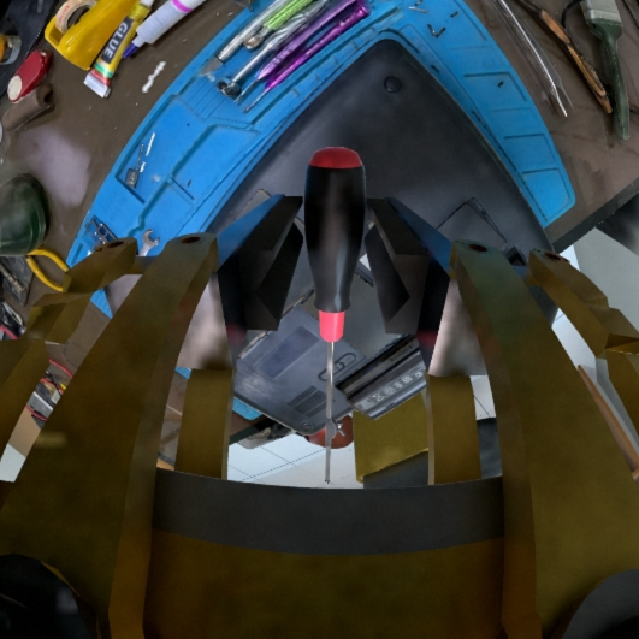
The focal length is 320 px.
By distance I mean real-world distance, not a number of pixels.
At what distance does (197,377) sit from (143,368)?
41 mm

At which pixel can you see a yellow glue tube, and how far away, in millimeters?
[99,77], 161 millimeters

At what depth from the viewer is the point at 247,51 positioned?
0.165 meters

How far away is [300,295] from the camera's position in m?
0.245

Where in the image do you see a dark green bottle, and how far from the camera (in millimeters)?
[17, 222], 193 millimeters

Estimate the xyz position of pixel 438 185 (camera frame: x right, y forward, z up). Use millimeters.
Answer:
(82, 193, 92)

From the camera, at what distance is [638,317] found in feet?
2.297

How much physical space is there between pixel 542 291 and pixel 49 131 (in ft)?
1.232

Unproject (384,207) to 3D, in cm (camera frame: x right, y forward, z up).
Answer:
(2.3, 10.4, 3.9)

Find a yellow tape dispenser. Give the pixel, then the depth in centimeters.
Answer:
(86,53), 13.7 centimeters

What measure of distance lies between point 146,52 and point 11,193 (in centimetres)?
18.6

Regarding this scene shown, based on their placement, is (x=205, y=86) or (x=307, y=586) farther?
(x=205, y=86)

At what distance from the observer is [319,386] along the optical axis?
307 millimetres

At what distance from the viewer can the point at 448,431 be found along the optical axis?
0.050 meters

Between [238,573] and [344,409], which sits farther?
[344,409]

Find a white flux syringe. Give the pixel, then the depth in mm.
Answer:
(184,3), 127 mm

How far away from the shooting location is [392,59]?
14.6 cm

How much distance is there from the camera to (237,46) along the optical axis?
160 millimetres

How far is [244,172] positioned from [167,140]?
2.84 inches

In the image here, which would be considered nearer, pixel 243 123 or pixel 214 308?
pixel 214 308

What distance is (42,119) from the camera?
17.7 cm

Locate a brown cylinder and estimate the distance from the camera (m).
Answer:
[39, 102], 0.152 m
